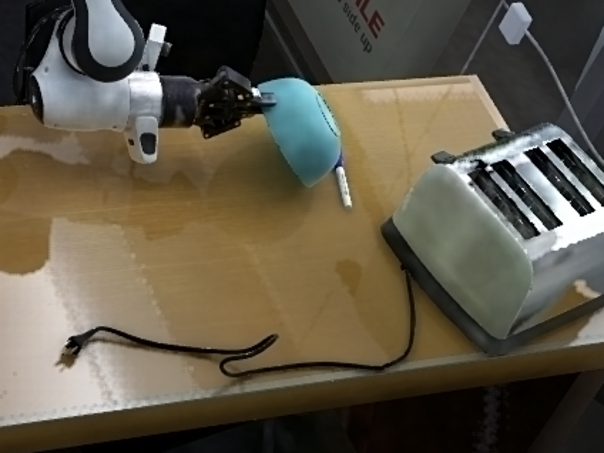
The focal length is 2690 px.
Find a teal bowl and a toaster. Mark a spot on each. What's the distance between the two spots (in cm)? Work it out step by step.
Teal bowl: pixel (312, 120), depth ≈ 390.5 cm
Toaster: pixel (499, 267), depth ≈ 384.6 cm
Difference across the image ≈ 34.0 cm
Depth difference = 390.5 - 384.6 = 5.9 cm
Distance = sqrt(difference across the image^2 + depth difference^2) = sqrt(34.0^2 + 5.9^2) = 34.5 cm
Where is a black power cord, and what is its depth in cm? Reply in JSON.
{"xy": [77, 345], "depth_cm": 358.5}
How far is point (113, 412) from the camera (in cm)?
356.4
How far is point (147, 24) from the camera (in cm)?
407.0
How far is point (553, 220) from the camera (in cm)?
391.1
